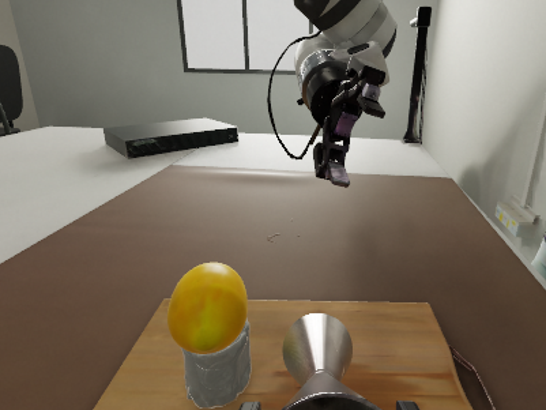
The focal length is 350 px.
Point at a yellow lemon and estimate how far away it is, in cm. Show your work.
Position in the image: (222, 307)
Endpoints: (207, 263), (207, 353)
Apparent span = 353 - 263 = 90 px
Real span ~ 7.3 cm
Distance from the camera = focal length * real span / apparent span = 350 * 7.3 / 90 = 28.4 cm
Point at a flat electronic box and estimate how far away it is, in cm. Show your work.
Position in the image: (147, 145)
Endpoints: (107, 144), (237, 131)
Apparent span = sqrt((237 - 107)**2 + (144 - 131)**2) = 131 px
Real span ~ 43.3 cm
Distance from the camera = focal length * real span / apparent span = 350 * 43.3 / 131 = 115.7 cm
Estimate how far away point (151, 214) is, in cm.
69.7
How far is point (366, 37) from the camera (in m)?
0.524
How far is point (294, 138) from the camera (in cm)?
140.2
